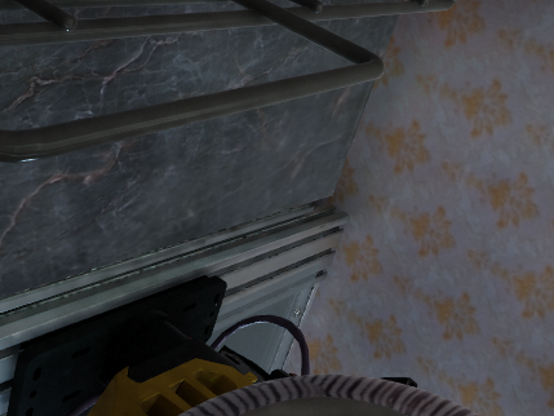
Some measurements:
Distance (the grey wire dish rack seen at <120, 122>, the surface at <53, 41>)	5.6 cm
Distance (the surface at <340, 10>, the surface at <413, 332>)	56.5 cm
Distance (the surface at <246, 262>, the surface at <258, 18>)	45.6 cm
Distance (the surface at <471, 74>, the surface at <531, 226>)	16.1 cm
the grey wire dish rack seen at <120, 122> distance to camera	13.4 cm
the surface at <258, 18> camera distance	23.5 cm
